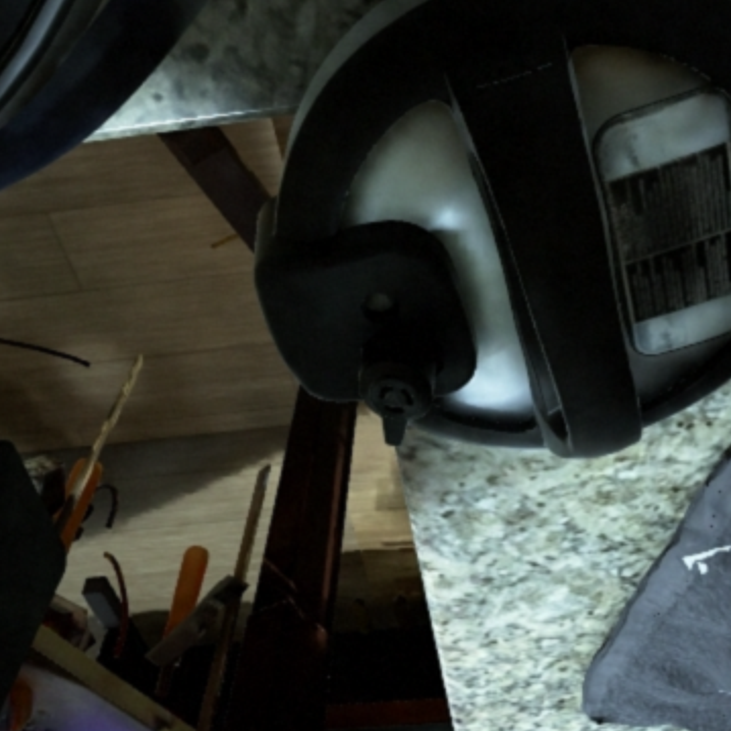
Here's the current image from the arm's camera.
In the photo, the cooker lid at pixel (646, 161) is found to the right of the gripper.
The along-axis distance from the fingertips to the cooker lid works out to 18.9 cm.
